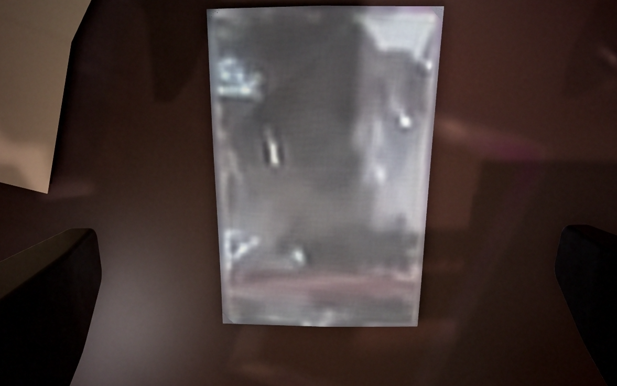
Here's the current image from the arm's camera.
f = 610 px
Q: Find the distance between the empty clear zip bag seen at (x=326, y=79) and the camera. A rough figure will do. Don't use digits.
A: thirteen centimetres
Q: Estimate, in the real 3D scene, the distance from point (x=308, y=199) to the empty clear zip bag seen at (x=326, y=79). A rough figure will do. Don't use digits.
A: three centimetres
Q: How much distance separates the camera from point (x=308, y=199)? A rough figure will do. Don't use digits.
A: fourteen centimetres
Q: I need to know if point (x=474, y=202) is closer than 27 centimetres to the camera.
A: yes
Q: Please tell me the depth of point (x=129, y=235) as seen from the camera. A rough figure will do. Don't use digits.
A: fourteen centimetres
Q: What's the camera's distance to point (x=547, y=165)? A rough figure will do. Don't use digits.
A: fourteen centimetres
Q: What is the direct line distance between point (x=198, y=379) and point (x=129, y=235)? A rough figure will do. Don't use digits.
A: four centimetres
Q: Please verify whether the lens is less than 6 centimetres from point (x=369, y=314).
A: no
